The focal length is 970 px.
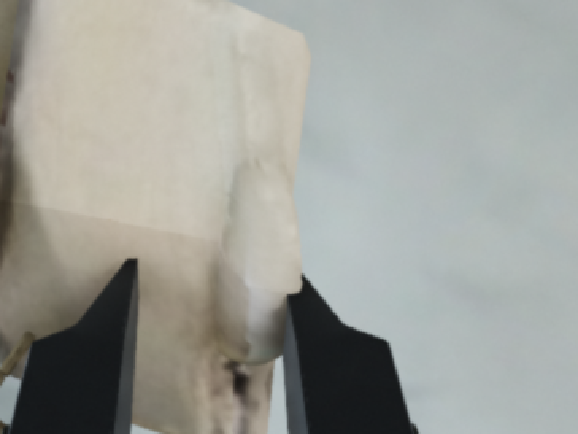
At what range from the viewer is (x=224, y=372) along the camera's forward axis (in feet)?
0.559

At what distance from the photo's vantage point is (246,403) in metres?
0.173

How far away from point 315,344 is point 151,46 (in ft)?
0.190

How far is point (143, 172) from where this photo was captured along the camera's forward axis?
158 millimetres

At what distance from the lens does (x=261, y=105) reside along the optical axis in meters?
0.157

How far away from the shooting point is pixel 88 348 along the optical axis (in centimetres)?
12.8

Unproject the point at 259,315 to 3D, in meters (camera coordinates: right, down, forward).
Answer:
(-0.004, 0.015, 0.149)

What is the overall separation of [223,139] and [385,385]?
52 millimetres

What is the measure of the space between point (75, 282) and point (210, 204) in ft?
0.093

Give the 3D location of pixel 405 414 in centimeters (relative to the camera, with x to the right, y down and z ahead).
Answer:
(1.4, 2.4, 12.0)

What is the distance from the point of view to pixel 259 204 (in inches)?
5.97

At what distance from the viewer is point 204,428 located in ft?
0.579

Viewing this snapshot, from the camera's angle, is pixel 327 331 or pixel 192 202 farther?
pixel 192 202

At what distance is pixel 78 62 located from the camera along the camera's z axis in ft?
0.522

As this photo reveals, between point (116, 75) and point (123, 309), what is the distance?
0.041m

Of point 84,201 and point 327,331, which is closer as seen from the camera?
point 327,331

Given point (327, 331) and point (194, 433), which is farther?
point (194, 433)
